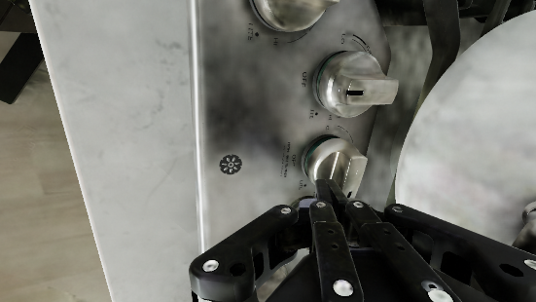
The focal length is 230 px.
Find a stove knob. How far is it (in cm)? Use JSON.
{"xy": [339, 86], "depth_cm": 14.2}
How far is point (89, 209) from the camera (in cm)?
15.4
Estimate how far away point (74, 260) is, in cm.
110.3
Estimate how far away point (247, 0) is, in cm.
13.4
